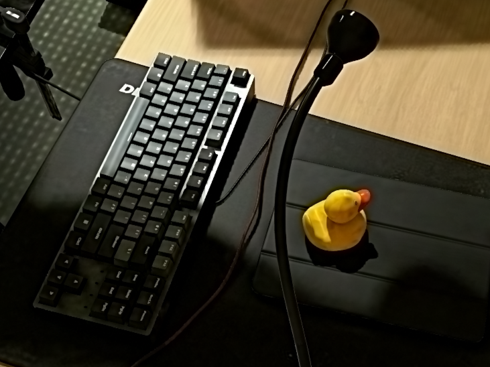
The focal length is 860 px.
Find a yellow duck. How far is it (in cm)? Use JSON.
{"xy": [320, 222], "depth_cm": 93.3}
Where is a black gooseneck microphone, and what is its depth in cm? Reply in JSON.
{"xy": [358, 33], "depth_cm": 51.4}
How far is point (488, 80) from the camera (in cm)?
110.6
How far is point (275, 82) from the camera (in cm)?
108.7
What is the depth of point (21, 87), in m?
1.298
